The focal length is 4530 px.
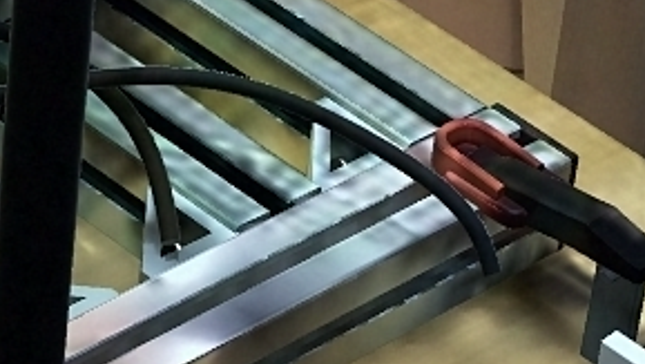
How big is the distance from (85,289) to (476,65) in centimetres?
23.7

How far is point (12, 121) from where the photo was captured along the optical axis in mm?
1173

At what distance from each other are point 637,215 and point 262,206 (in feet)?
0.49

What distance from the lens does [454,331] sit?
1.44 meters

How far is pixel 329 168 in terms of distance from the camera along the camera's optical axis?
56.95 inches

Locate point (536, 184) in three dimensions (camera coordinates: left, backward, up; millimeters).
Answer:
(-68, -1429, -1)

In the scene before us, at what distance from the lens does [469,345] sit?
56.57 inches

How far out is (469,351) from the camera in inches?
56.45

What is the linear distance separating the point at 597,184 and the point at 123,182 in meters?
0.17

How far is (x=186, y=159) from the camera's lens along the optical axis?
4.718ft

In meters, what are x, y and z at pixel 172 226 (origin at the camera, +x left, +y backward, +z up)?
(0.046, -1.395, -0.014)

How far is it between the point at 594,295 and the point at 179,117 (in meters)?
0.15

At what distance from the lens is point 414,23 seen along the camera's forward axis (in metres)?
1.59

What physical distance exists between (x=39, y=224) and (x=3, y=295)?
2.8 cm

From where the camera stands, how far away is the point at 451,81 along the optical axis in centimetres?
155.9

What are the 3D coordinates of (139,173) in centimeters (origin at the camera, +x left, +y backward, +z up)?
(5.8, -143.8, 0.3)

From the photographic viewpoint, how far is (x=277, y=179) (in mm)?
1434

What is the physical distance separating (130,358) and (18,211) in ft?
0.57
